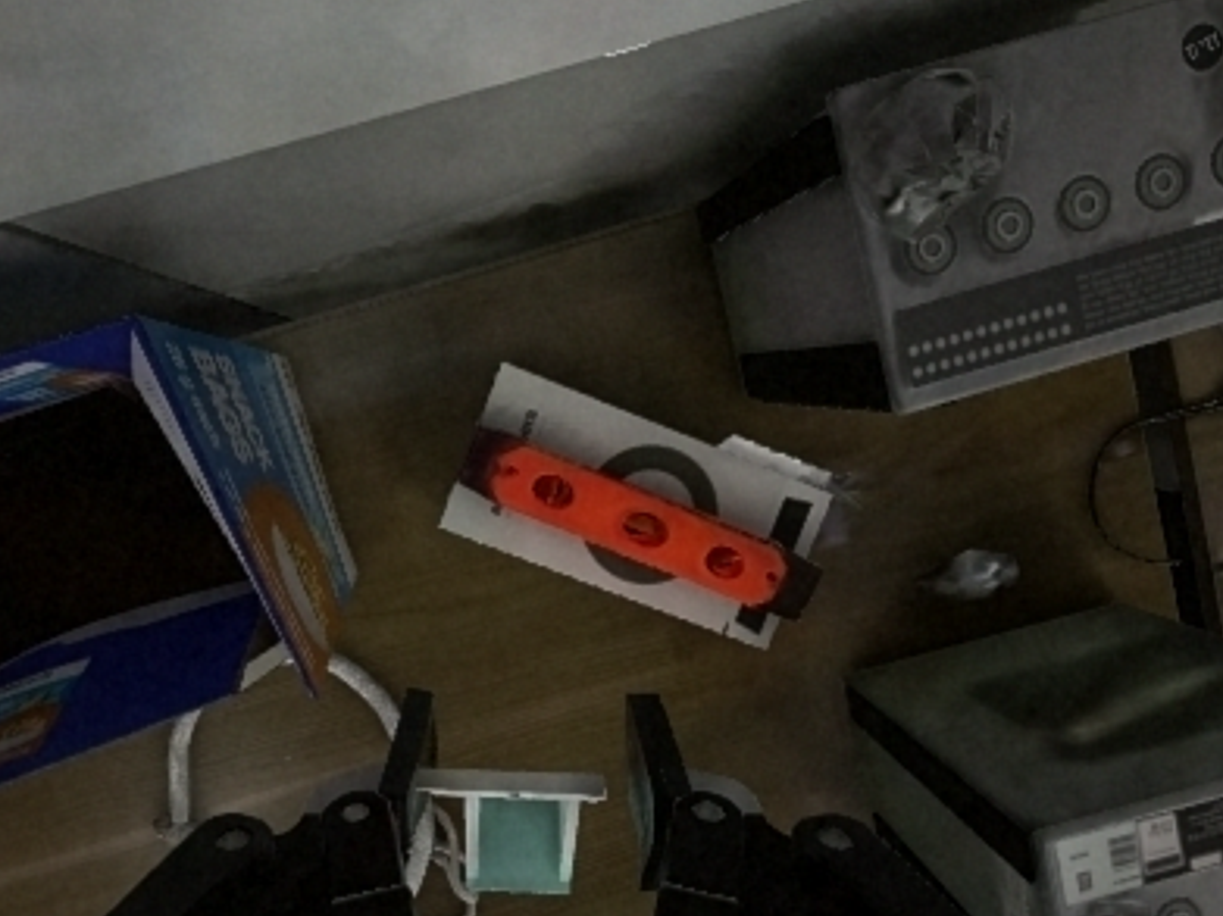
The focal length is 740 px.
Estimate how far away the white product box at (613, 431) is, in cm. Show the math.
True span: about 23.0 cm
Edge pixels: (491, 382), (822, 516)
Apparent span = sqrt((822 - 491)^2 + (516 - 382)^2) = 357 px
Distance from the camera = focal length * true span / apparent span = 740 * 23.0 / 357 = 47.7 cm
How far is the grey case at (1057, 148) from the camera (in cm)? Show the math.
True span: about 13.9 cm
Edge pixels: (1027, 37), (1114, 352)
Apparent span = sqrt((1114 - 1027)^2 + (352 - 37)^2) = 327 px
Distance from the camera = focal length * true span / apparent span = 740 * 13.9 / 327 = 31.5 cm
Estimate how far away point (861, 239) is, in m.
0.315
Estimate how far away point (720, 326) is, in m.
0.518
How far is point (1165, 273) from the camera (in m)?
0.322
